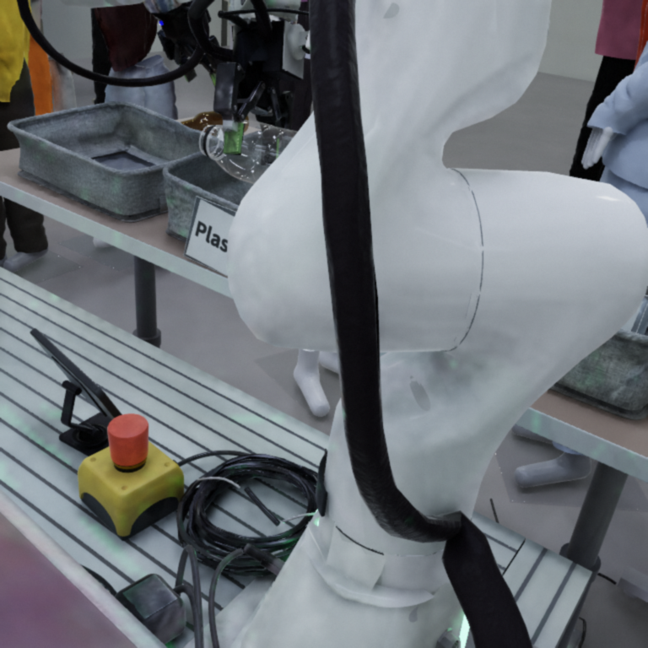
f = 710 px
Comparing the grey fabric basket seen at column 75, row 155 with the emergency stop button seen at column 142, row 486, the object at greater depth is the grey fabric basket.
The distance between the lens and the phone seen at column 51, row 351 is 29.5 in.
From the camera's viewpoint, the closer of the spot at column 315, row 568 and the spot at column 483, row 386 is the spot at column 483, row 386.
The distance separating the phone seen at column 51, row 351 and the spot at column 315, row 568 is roughly 15.8 in.
The spot at column 266, row 564 sits 23.5 in from the camera.
From the camera's viewpoint, the farther of the spot at column 539, row 423 and the spot at column 570, row 305 is the spot at column 539, row 423.
The distance of the grey fabric basket seen at column 75, row 155 from the emergency stop button seen at column 142, row 486 is about 21.9 in.
